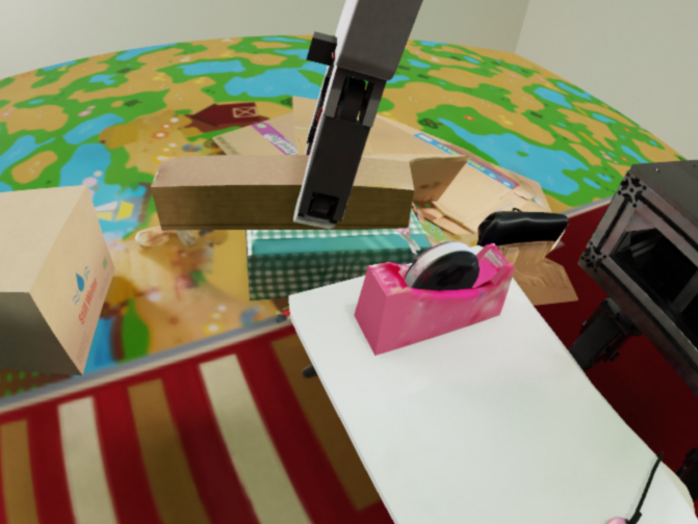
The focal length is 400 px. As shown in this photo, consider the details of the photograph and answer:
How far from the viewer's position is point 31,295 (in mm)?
429

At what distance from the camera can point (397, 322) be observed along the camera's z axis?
40.4 cm

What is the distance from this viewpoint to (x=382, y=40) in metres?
0.262

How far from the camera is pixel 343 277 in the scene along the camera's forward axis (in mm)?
743

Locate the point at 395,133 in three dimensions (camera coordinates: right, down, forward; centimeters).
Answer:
(15.4, -43.0, 129.9)

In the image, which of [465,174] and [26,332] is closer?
[26,332]

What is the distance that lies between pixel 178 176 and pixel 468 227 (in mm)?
750

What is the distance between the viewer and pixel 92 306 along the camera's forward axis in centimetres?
62.6

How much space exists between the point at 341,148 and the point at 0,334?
0.606 meters

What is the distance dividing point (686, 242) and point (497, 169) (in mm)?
885

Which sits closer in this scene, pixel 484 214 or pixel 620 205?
pixel 620 205

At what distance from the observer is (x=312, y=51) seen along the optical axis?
0.327 m

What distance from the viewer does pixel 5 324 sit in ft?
1.499

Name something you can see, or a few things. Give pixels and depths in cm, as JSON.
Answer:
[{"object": "pink tape dispenser", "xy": [386, 296], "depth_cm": 37.1}]

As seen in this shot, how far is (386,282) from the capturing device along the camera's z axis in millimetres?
384

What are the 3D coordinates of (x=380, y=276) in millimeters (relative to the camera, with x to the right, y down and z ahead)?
(30, 14, 390)

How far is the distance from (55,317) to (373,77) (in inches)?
21.63

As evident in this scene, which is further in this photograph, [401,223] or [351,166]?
[401,223]
